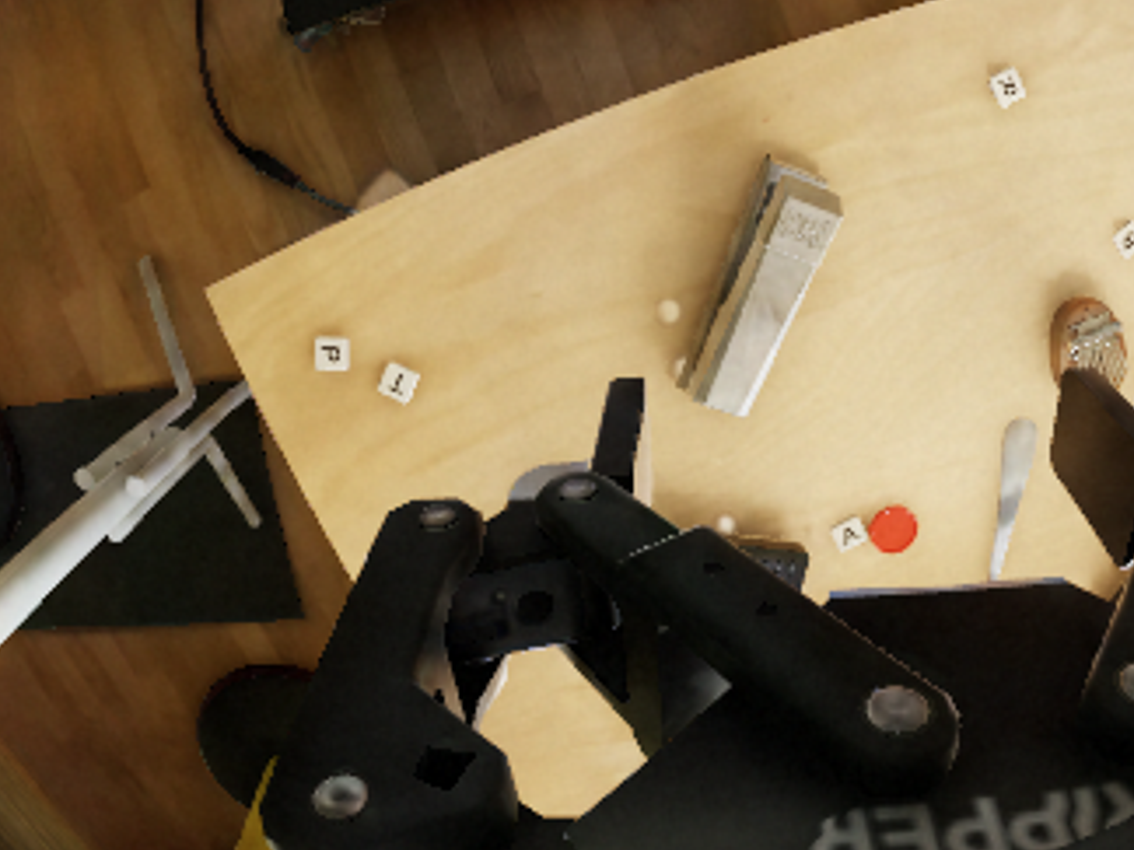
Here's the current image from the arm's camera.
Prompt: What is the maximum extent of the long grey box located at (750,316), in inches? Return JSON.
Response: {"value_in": 5.4}

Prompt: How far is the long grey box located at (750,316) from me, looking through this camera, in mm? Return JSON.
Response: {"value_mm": 442}

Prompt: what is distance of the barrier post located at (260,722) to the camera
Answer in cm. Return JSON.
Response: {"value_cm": 128.4}

